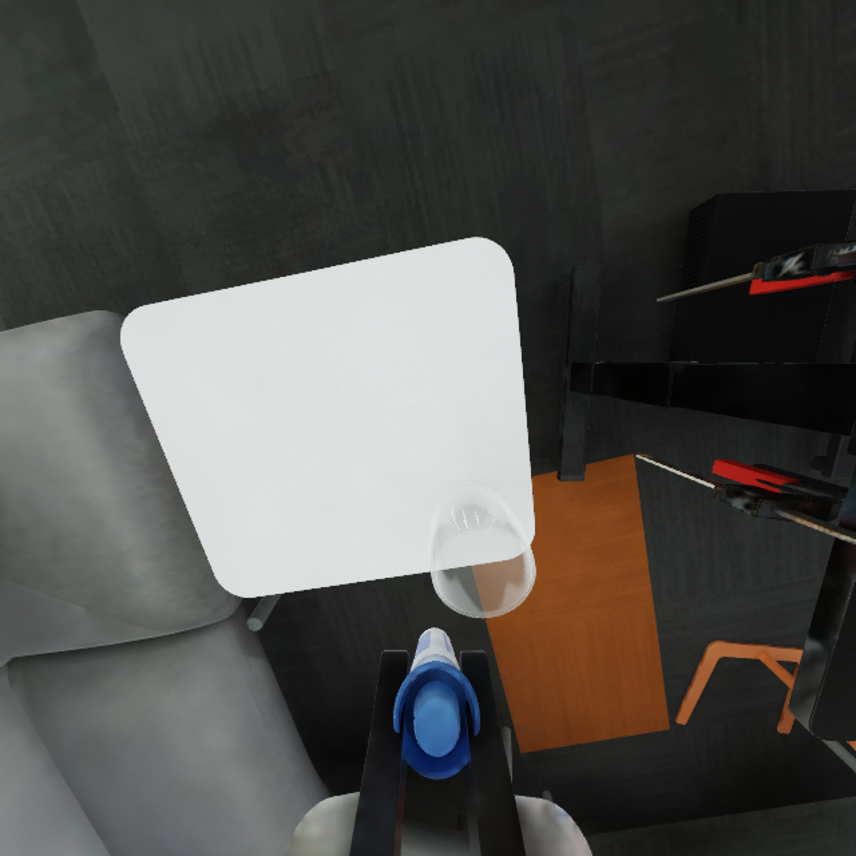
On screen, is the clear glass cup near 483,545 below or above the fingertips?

above

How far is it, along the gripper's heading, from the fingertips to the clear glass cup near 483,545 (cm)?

21.5 centimeters

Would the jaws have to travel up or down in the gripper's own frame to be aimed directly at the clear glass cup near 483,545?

down

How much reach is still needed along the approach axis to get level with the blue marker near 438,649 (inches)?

0.4 inches

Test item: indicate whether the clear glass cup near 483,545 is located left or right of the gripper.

right

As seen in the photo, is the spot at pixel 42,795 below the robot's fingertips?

yes

